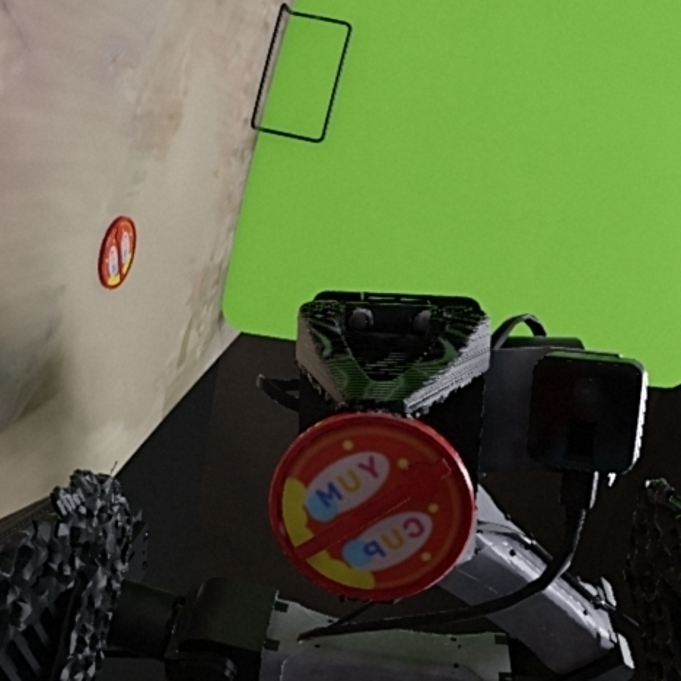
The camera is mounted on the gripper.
1. what depth is the surface at (435, 476) at
[A] 22.9 inches
[B] 11.1 inches
[C] 2.6 inches
[D] 5.3 inches
D
2. distance from camera to the red lid at pixel (372, 511)?
[A] 0.5 inches
[B] 1.2 inches
[C] 5.4 inches
[D] 2.5 inches
C
3. Which is closer to where the photo was taken from, the surface at (298, 518) or the surface at (356, 177)?
[A] the surface at (298, 518)
[B] the surface at (356, 177)
A
4. Out of the surface at (492, 347) and the surface at (664, 70), which is closer in?
[A] the surface at (492, 347)
[B] the surface at (664, 70)
A
5. Estimate the camera's range to the surface at (495, 425).
[A] 9.3 inches
[B] 14.6 inches
A
